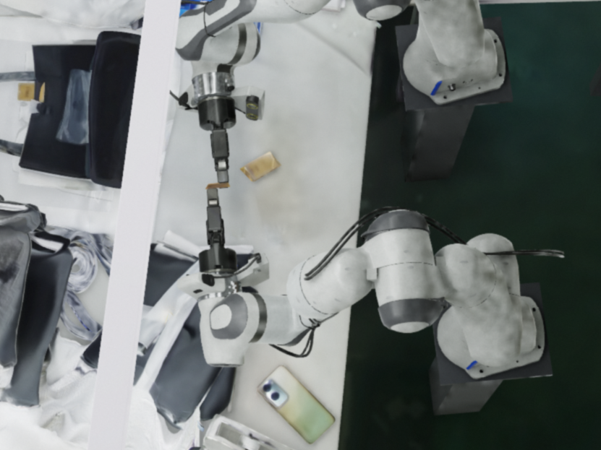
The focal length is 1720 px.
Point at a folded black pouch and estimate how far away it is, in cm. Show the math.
Pixel: (74, 84)
Opposite edges: (22, 183), (40, 41)
Span in pixels = √((40 − 22)² + (183 − 41)²) = 143 px
Actual span ≈ 32.4 cm
Depth = focal length × actual span / span in pixels = 1720 × 32.4 / 143 = 389.7 cm
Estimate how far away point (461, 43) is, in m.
3.40
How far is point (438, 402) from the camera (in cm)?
415.6
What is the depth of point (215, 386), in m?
3.56
